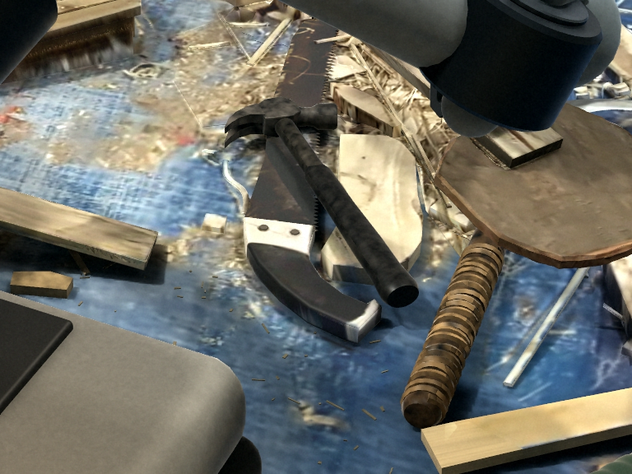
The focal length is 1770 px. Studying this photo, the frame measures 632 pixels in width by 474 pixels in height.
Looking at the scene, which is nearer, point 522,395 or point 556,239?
point 556,239

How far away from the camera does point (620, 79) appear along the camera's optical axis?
2015 mm

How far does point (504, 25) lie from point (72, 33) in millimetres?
1095

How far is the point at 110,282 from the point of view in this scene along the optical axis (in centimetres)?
168.3

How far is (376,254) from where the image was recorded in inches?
65.53

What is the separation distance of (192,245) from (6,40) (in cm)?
83.4

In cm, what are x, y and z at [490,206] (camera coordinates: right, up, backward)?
(13.3, 2.3, -135.8)

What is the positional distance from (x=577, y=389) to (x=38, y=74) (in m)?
0.737

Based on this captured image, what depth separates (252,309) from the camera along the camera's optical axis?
5.451 ft

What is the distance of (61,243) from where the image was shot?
1.668 meters

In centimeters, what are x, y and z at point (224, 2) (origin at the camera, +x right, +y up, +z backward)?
(-11.1, 28.3, -213.7)

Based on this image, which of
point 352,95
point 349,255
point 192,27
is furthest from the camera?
point 192,27

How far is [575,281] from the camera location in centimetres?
168.7

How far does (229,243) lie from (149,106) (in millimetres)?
264

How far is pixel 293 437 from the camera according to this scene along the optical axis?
152.2cm

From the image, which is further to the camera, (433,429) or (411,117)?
(411,117)

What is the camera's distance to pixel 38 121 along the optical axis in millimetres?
1903
